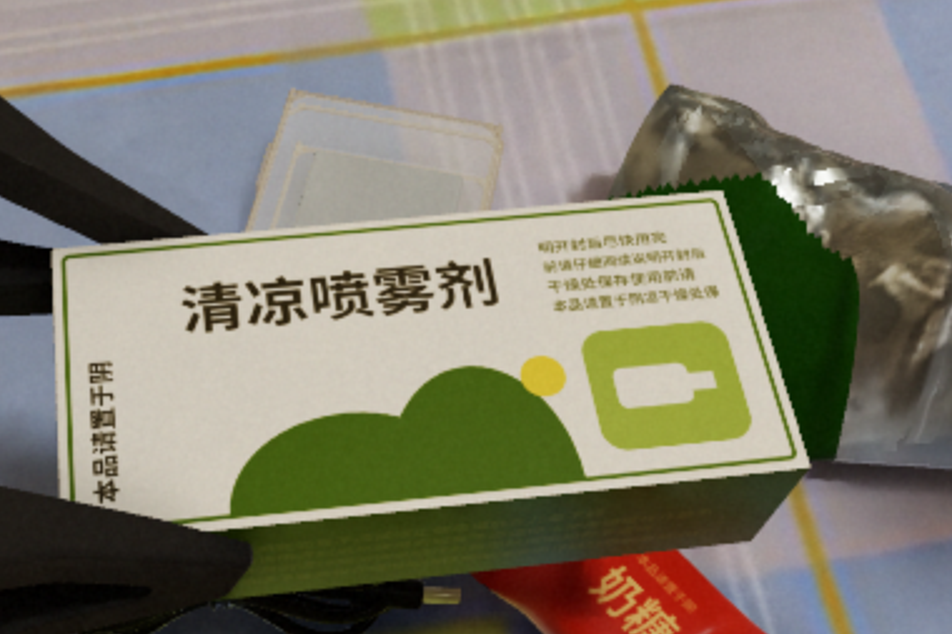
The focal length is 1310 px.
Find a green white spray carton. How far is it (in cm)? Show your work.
Location: (261, 357)
Endpoints: (57, 431), (779, 368)
Size in pixels = √((779 − 57)² + (431 − 368)²) = 725 px
Physical size ≈ 11.4 cm
Depth = focal length × physical size / size in pixels = 1310 × 11.4 / 725 = 20.6 cm
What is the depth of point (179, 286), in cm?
21.4
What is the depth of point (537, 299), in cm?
21.4
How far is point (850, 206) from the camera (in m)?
0.29
